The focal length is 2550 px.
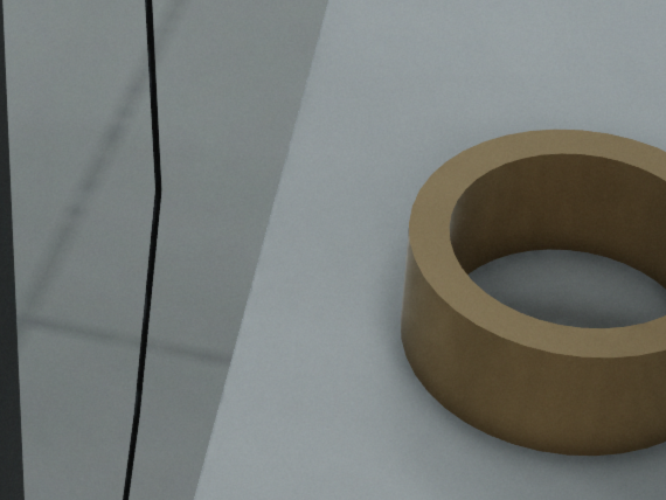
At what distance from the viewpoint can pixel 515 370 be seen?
0.665 metres

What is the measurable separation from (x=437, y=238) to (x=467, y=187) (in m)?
0.024

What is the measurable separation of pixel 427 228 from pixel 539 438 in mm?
64

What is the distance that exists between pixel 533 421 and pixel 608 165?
3.38 inches

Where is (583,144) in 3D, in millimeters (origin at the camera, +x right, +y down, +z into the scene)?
(71, -30, 721)

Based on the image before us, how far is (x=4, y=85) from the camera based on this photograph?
1286mm

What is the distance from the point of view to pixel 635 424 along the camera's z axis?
0.675 m

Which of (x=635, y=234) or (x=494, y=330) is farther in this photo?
(x=635, y=234)

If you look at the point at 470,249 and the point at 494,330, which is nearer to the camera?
the point at 494,330

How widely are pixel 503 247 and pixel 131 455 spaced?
565 millimetres

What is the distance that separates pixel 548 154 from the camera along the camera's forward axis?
0.717m

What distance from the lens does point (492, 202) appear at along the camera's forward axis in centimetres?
72.0

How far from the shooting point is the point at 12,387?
1.415m

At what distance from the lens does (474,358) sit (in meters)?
0.670

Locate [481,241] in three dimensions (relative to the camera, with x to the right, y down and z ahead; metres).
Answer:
(0.043, -0.003, 0.728)

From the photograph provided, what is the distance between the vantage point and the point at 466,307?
668 millimetres
